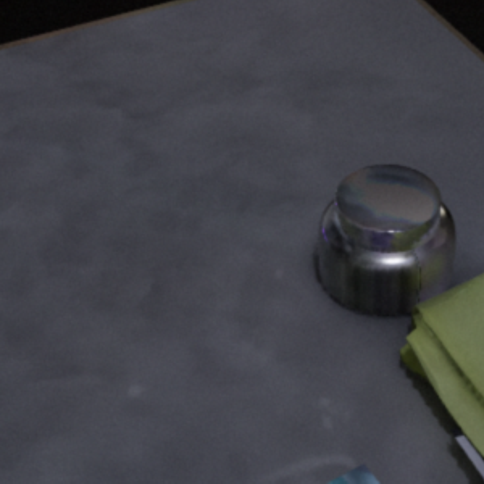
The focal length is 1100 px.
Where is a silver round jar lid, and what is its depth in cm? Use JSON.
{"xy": [402, 208], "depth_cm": 62.7}
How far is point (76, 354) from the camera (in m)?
0.636
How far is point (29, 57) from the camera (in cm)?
88.2
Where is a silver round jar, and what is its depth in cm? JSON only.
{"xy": [371, 286], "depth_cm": 62.8}
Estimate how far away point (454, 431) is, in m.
0.560
